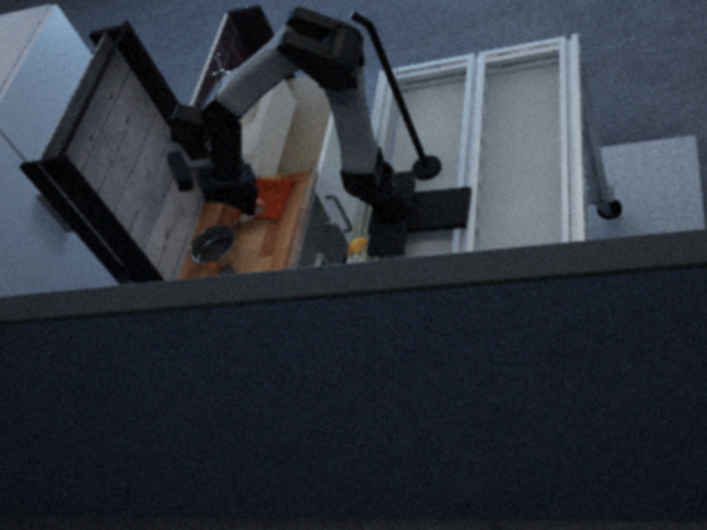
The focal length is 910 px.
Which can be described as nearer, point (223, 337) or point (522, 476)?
point (223, 337)

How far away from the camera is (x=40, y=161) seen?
4.811ft

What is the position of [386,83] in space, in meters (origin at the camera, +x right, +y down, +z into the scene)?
(0.073, -0.400, 1.995)

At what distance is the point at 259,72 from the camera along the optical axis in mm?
1457

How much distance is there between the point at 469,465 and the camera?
1.70 meters

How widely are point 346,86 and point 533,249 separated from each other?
40.1 centimetres

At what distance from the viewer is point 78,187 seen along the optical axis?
1505mm

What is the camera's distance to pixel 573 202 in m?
1.61

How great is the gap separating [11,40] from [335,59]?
134.6 centimetres

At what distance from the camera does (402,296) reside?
1.30 metres

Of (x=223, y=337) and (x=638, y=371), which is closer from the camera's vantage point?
(x=638, y=371)

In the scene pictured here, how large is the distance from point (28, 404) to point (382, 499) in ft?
2.40

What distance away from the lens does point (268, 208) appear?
6.054 feet

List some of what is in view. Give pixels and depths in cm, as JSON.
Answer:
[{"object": "silver pot", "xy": [211, 246], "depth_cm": 184.2}]

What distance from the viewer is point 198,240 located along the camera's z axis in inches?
72.19

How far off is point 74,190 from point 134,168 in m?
0.21

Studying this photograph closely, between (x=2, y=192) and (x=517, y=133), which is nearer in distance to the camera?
(x=517, y=133)

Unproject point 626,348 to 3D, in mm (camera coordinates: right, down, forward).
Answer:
(398, 121, 1317)
